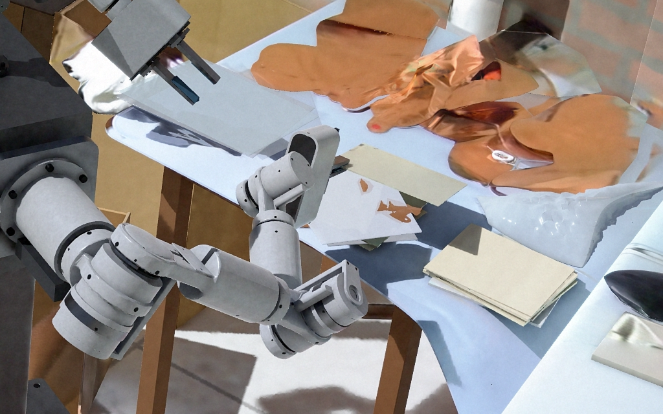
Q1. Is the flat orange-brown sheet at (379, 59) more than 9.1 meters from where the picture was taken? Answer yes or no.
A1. no

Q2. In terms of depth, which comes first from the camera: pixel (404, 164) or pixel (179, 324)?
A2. pixel (404, 164)

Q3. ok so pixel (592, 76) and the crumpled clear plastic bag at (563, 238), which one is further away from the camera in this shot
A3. pixel (592, 76)

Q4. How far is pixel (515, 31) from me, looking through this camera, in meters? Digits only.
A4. 3.83

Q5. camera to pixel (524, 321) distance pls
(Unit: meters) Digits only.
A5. 3.03

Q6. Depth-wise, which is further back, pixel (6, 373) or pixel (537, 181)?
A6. pixel (537, 181)

